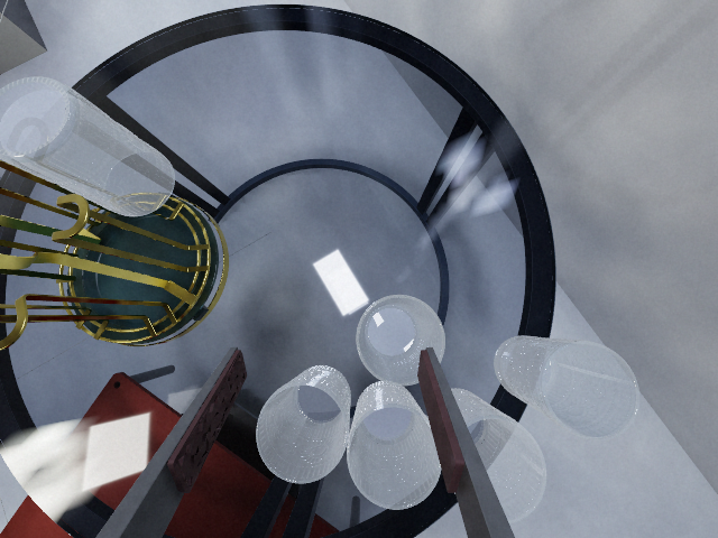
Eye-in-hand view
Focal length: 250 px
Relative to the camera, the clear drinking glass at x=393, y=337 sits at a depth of 31.1 cm.
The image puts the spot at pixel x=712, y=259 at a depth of 41.2 cm.
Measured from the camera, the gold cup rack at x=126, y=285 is 32.8 cm away.
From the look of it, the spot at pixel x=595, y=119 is 45.2 cm from the camera.
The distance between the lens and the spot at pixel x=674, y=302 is 49.6 cm.
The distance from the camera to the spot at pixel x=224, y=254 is 33.1 cm.
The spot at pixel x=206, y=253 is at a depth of 32.1 cm.
